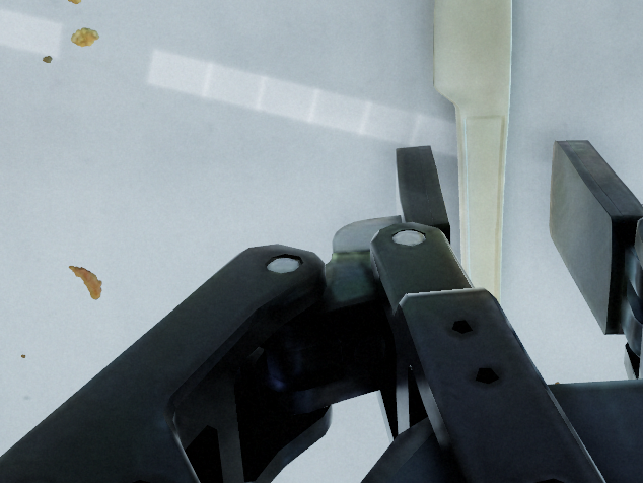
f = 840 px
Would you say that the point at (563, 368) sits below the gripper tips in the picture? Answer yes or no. yes
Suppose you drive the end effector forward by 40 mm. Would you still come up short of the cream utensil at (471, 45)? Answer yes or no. no
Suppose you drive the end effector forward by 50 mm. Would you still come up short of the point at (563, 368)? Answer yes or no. no
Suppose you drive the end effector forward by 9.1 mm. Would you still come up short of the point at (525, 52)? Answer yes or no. yes
